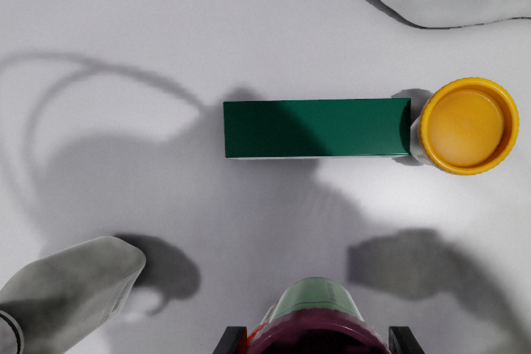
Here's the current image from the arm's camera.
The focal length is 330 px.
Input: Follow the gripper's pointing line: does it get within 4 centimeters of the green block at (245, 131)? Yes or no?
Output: No
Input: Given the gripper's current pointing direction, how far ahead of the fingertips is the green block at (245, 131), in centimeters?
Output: 8.3 centimeters.
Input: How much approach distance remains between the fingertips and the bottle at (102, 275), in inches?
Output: It's 2.6 inches.
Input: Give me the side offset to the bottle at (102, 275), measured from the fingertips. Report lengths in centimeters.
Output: It comes to 12.3 centimeters to the left.
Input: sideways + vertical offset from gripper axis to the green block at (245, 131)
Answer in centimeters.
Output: It's 4.1 centimeters to the left and 8.9 centimeters up in the gripper's frame.
